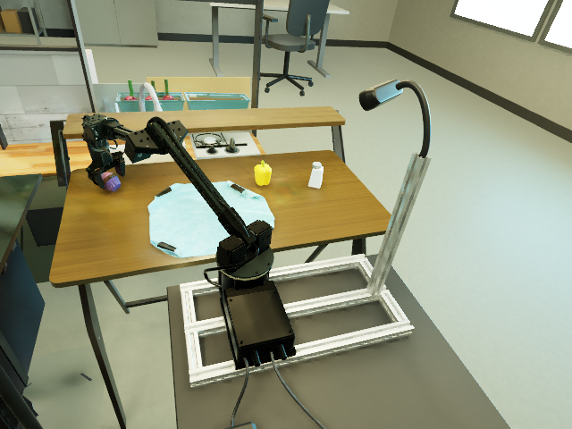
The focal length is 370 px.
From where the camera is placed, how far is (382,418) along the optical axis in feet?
1.75

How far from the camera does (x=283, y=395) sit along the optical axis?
1.797 feet

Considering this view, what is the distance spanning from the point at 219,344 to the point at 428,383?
343 millimetres

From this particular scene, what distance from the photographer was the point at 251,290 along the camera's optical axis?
2.006 ft

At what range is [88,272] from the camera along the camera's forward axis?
0.73m

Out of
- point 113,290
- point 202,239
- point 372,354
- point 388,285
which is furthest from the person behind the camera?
point 113,290

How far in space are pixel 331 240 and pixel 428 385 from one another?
38.8cm

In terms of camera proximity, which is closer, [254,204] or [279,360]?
[279,360]

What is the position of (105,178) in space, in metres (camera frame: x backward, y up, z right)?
(-0.923, 0.091, -0.457)

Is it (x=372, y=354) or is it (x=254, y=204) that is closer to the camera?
(x=372, y=354)

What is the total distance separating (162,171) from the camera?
1055 millimetres

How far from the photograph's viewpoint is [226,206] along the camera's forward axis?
60.0 centimetres

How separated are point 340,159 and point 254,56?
0.66 meters

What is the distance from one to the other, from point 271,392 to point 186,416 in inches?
4.88

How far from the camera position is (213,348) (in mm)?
598

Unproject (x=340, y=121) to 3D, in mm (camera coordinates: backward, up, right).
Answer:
(-1153, 292, 173)

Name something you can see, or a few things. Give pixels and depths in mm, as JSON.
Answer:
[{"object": "yellow bell pepper", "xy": [262, 171], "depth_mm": 1011}, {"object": "white shaker", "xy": [317, 172], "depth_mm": 1038}]

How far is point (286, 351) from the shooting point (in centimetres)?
56.6
